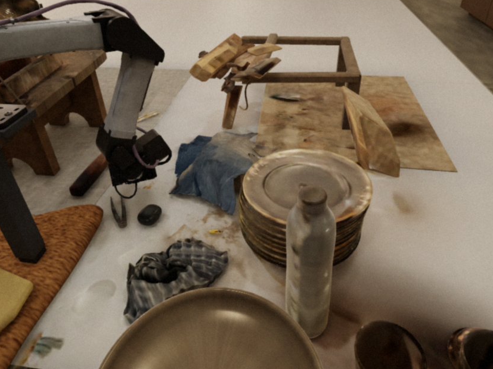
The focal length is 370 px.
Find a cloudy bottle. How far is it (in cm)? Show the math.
Location: (316, 243)
Edge pixels: (286, 261), (332, 262)
Span in the image = sqrt((332 - 286)**2 + (262 - 261)**2) = 46 px
Real span ~ 7.5 cm
Depth = focal length * real span / span in the image = 370 * 7.5 / 46 = 60.3 cm
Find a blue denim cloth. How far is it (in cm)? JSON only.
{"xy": [228, 151], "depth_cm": 107.2}
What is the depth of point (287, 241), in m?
0.60
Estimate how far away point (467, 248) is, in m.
0.86
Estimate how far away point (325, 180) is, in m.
0.84
